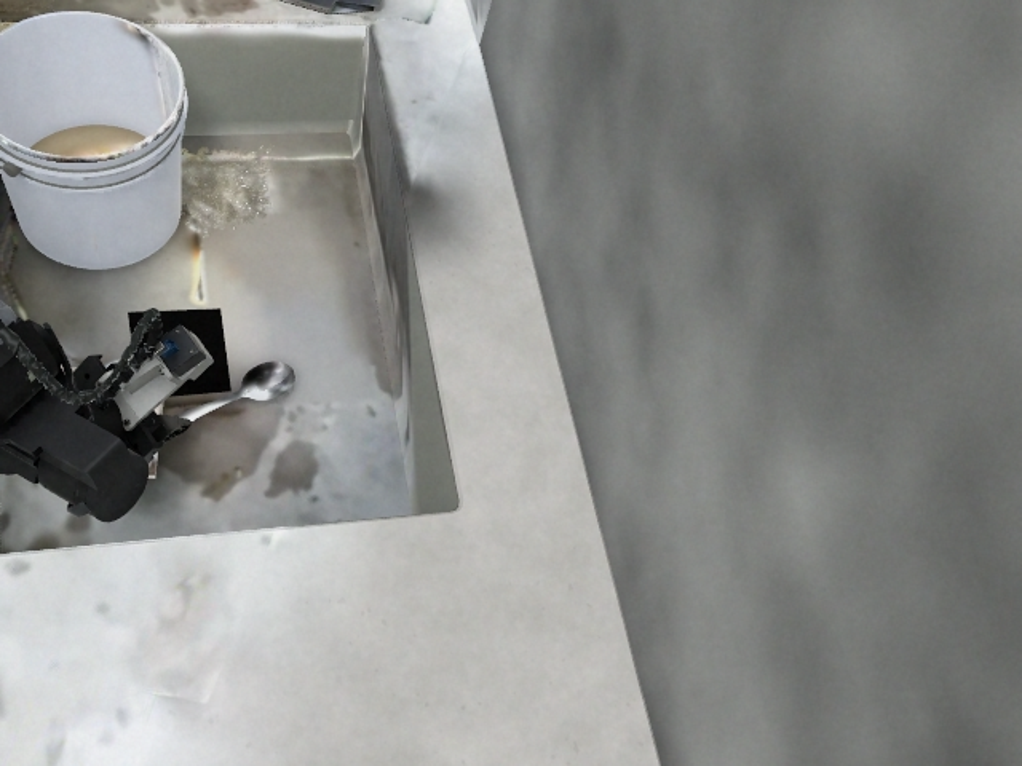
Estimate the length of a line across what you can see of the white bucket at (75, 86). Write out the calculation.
Physical size ≈ 24.9 cm
Edge pixels: (94, 12), (94, 269)
Apparent size = 269 − 12 = 257 px
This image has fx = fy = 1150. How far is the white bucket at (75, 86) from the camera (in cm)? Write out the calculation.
Depth = focal length × physical size ÷ apparent size = 1150 × 24.9 ÷ 257 = 111.4 cm
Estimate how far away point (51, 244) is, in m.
1.140
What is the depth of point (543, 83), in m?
1.048
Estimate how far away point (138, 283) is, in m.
1.173
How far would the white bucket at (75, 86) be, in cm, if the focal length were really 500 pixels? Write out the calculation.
Depth = focal length × physical size ÷ apparent size = 500 × 24.9 ÷ 257 = 48.4 cm
